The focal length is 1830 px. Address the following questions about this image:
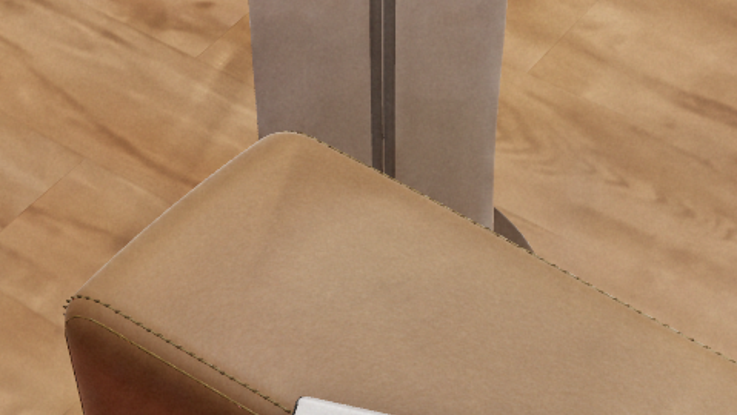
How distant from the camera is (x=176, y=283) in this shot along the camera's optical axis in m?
0.517

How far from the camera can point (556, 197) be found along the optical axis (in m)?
1.505

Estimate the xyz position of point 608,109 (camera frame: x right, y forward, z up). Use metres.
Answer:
(0.206, 1.577, 0.084)

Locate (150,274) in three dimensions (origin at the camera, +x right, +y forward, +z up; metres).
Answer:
(-0.062, 0.520, -0.019)

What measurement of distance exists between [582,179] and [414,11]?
782mm

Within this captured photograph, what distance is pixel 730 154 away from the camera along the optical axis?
1.539 meters

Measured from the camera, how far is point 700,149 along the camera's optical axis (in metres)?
1.543

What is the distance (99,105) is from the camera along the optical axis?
1.585m

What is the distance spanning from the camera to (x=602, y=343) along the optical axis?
502mm

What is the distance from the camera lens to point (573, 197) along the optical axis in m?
1.505

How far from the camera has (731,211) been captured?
1493mm

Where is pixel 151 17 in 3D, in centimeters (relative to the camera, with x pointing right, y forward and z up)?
(-19.9, 166.6, 17.4)

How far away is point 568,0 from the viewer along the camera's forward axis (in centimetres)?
167.9
